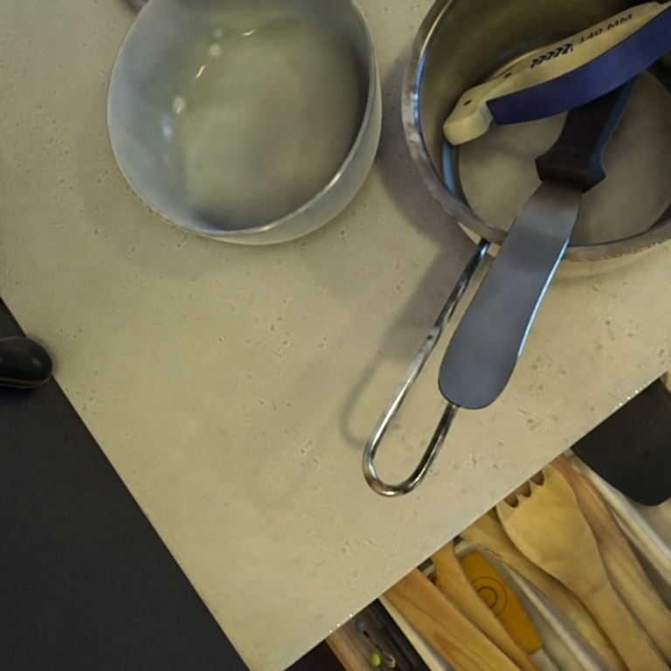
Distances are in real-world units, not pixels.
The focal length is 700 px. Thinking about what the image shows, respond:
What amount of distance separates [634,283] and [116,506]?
0.36 m

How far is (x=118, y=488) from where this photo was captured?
19.16 inches

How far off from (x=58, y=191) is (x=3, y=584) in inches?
11.95

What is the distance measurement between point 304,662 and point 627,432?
29.6 cm

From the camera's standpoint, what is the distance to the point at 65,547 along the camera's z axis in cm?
40.1

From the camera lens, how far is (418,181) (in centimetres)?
46.0

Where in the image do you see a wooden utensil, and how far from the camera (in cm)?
(483, 616), 53.4 cm

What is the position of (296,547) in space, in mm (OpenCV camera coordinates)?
(-26, 140, 461)

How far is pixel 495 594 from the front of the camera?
1.854ft

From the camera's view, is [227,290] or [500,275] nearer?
[500,275]

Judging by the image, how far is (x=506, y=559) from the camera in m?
0.52

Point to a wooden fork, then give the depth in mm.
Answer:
(552,524), 516 mm

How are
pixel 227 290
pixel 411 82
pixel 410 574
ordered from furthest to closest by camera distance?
pixel 410 574, pixel 227 290, pixel 411 82

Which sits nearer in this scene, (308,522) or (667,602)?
(308,522)

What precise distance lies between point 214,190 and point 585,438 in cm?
32.3

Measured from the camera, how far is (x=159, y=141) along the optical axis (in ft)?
1.61

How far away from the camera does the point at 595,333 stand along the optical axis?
42.4 centimetres

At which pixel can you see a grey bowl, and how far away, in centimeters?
(266, 165), 48.5 centimeters

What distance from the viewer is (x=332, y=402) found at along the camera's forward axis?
0.46 meters

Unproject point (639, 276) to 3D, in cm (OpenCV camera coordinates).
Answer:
(18.3, -3.6, 42.0)

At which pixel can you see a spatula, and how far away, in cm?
(581,140), 36.3 cm
